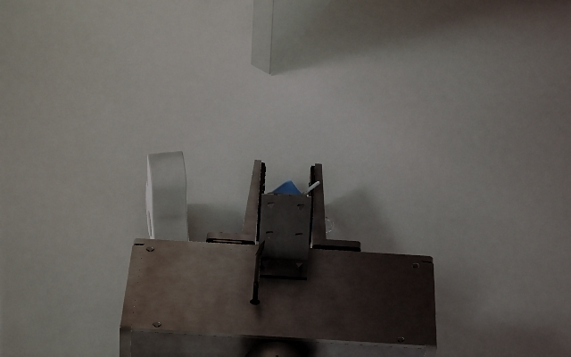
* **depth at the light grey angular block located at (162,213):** 1.30 meters
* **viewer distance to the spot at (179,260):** 1.24 meters
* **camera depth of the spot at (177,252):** 1.25 meters
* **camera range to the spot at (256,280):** 1.21 meters
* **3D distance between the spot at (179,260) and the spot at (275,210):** 0.06 meters
